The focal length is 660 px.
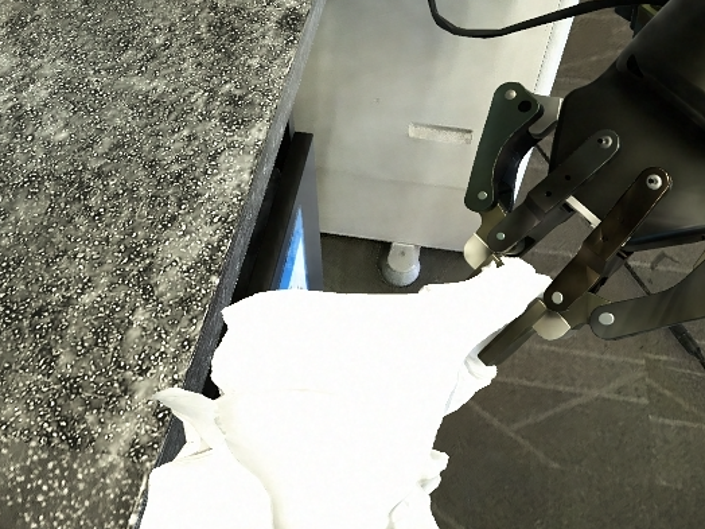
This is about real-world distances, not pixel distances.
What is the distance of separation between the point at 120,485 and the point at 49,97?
0.27 metres

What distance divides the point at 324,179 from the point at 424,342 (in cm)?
101.7

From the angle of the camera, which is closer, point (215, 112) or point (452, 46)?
point (215, 112)

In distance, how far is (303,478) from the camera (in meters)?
0.25

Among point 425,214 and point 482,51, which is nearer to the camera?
point 482,51

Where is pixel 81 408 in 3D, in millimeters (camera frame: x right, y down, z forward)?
(-130, 69, 319)

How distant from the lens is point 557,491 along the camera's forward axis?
114.7 centimetres

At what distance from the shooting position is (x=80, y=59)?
463 mm

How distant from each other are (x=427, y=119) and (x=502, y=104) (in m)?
0.81

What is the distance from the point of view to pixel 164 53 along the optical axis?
46.8 cm

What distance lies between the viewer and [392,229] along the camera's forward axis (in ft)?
4.42

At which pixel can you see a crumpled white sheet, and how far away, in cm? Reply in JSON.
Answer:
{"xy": [373, 389], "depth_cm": 26.1}

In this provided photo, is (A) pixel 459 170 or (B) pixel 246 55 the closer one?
(B) pixel 246 55

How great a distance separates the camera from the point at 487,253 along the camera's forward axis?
0.29 meters

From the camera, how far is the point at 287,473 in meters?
0.26

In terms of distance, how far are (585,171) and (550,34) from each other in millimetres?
731

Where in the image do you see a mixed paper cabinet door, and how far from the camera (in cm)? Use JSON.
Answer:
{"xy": [298, 190], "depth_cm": 63.2}

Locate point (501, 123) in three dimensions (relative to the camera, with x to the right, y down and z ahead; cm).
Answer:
(6.5, -6.2, 28.8)

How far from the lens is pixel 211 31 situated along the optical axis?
481 millimetres
